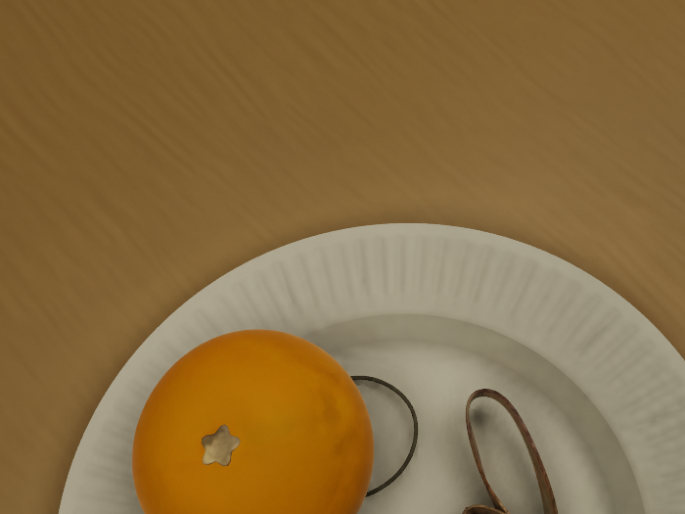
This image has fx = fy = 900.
Distance from camera: which is greater, the orange fruit @ (248, 493) or the surface at (33, 316)? surface at (33, 316)
Who is nearer to the camera, the surface at (235, 363) or the surface at (423, 200)? surface at (235, 363)
Which one is more in the foreground, the surface at (322, 382) or the surface at (199, 284)? surface at (322, 382)
Camera-to-surface at (97, 254) range (millimeters)? Leave out the unit. 353
